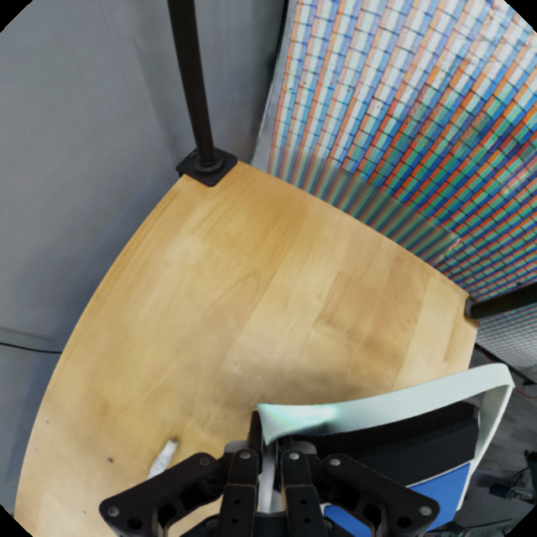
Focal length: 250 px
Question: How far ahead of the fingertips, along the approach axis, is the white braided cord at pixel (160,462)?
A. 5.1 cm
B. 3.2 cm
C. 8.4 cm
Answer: C. 8.4 cm

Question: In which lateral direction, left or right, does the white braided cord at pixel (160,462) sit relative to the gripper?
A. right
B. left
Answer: B. left

